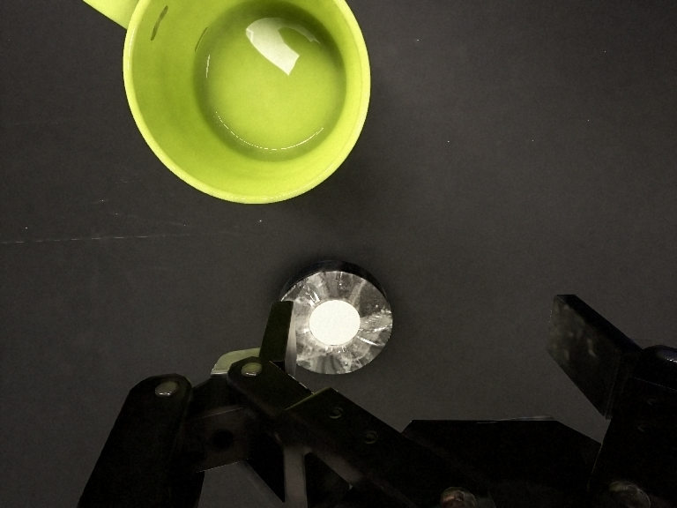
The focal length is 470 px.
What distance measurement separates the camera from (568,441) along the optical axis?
0.294 ft

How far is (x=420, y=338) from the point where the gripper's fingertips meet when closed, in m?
0.147

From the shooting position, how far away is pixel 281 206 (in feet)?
0.904

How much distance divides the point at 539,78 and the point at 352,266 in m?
0.148

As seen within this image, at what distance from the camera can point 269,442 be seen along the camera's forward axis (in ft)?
0.367

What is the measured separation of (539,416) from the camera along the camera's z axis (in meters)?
0.099

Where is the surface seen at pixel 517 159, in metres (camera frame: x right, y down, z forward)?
(0.105, -0.055, 0.272)

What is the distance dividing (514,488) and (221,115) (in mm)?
224

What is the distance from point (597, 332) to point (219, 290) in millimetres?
219

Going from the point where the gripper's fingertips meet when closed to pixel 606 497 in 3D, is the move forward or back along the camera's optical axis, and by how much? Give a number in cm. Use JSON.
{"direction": "back", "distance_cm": 10.1}

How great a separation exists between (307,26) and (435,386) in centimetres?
24.0

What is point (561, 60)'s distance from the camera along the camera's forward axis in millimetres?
254

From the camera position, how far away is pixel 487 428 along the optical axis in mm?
94

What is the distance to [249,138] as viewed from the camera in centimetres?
25.3

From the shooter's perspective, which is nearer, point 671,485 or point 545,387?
point 671,485

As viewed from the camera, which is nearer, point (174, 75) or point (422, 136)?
point (174, 75)

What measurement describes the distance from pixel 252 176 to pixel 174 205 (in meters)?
0.086

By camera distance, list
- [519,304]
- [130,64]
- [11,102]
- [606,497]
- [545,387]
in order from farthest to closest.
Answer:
1. [545,387]
2. [519,304]
3. [11,102]
4. [130,64]
5. [606,497]

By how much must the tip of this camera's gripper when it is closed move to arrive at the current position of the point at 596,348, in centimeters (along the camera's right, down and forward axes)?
(4.4, 0.7, -3.9)

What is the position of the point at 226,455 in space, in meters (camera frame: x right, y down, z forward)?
(-0.026, 0.047, 0.109)

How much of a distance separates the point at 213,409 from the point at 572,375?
0.107 metres

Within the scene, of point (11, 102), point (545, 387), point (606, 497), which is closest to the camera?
point (606, 497)

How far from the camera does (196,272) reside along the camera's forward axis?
0.944 ft

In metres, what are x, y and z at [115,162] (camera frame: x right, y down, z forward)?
(-0.126, -0.052, 0.263)

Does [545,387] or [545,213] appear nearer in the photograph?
[545,213]

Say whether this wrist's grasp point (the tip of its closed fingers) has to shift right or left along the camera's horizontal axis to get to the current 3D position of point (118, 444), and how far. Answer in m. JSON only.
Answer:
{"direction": "left", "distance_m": 0.070}

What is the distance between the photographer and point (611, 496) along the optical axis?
2.69 inches
